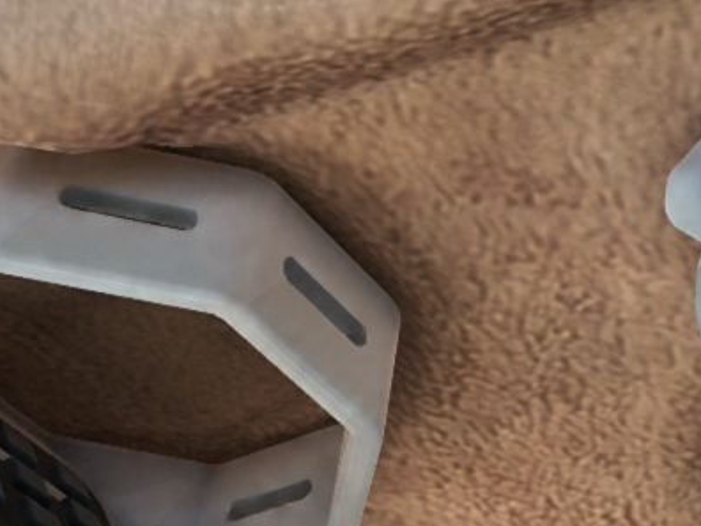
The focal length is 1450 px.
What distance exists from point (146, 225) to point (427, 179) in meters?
0.04

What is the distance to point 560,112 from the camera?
0.703 ft

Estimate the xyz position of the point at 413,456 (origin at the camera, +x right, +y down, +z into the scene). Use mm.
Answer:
(12, 37, 280)

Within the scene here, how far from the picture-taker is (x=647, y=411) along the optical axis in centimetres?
26.2

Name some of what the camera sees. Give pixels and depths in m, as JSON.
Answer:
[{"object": "pale angular gadget", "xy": [25, 523], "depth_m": 0.242}]

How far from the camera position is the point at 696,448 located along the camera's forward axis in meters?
0.27

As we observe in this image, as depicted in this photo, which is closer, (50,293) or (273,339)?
(273,339)

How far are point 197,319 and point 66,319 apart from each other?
2.4 centimetres

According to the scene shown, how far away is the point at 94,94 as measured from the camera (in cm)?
20.3

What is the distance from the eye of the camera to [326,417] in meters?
0.28

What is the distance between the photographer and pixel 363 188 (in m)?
0.23

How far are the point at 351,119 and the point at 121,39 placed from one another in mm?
38

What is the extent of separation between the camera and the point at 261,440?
0.29 m

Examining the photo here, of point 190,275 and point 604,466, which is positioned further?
point 604,466

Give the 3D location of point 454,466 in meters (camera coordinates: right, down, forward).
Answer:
(0.020, 0.040, 0.281)

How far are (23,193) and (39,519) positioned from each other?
5.8cm

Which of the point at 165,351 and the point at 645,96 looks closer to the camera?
the point at 645,96

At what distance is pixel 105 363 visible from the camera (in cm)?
27.1
